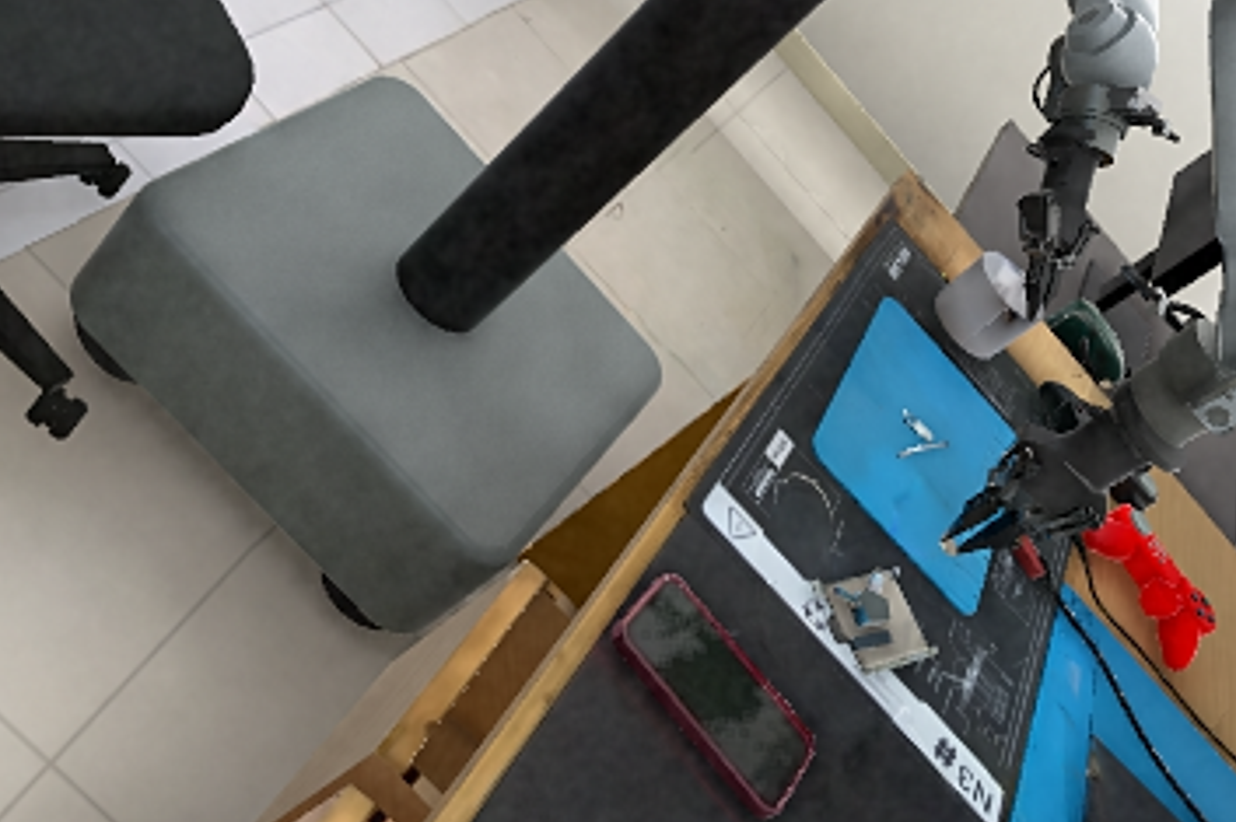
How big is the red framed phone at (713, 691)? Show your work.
Physical span ≈ 15.3 cm
Opposite edges: (637, 600), (794, 788)
Apparent span = sqrt((794 - 637)^2 + (788 - 600)^2) = 245 px
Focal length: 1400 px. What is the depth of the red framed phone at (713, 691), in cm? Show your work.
Distance = focal length * physical span / apparent span = 1400 * 15.3 / 245 = 87.4 cm
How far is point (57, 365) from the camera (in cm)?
155.7
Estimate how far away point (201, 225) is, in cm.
155.3
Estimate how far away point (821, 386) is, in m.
1.173
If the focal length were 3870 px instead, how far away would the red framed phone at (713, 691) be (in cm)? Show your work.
Distance = focal length * physical span / apparent span = 3870 * 15.3 / 245 = 241.7 cm
